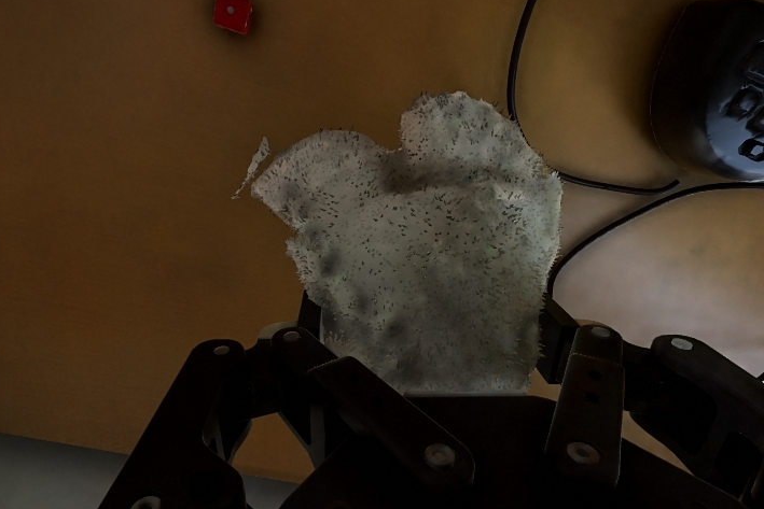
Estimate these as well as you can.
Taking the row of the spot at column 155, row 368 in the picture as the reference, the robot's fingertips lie above it.
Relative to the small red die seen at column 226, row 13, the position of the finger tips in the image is lower.
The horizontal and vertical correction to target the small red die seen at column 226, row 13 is 8.2 cm to the left and 11.1 cm up.
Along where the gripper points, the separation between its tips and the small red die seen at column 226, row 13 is 7.4 cm.
